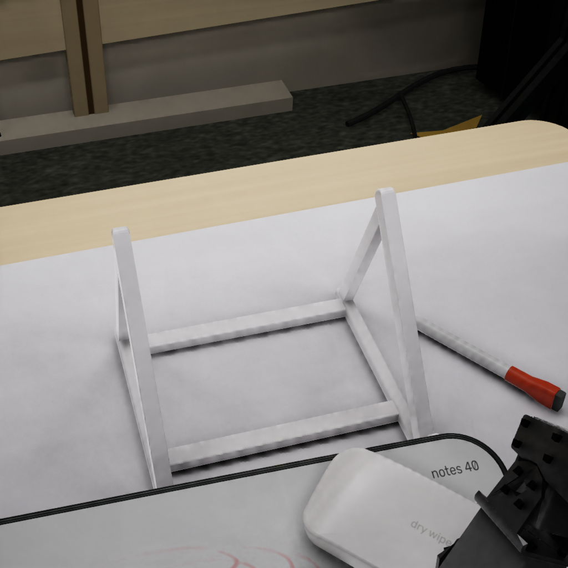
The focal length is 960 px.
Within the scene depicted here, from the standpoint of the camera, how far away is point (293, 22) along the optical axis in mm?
2144

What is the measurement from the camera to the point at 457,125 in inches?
85.71

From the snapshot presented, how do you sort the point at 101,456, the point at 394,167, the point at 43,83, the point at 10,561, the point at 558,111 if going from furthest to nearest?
1. the point at 43,83
2. the point at 558,111
3. the point at 394,167
4. the point at 101,456
5. the point at 10,561

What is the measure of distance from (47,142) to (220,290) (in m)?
1.42

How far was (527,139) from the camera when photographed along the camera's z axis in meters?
0.95

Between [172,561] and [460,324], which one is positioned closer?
[172,561]

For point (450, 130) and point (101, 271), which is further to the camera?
point (450, 130)

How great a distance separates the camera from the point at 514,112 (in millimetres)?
1846

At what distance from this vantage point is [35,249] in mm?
800

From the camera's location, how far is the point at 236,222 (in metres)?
0.84

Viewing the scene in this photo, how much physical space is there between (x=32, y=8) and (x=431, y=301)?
4.672ft

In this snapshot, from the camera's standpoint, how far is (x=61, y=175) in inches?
77.99

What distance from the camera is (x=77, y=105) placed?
206.6cm

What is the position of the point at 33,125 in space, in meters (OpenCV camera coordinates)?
(-0.539, -0.341, 2.053)

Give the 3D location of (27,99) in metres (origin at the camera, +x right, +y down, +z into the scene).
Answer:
(-0.550, -0.396, 2.050)

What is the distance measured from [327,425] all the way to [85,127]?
155.5 cm

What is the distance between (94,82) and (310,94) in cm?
51.5
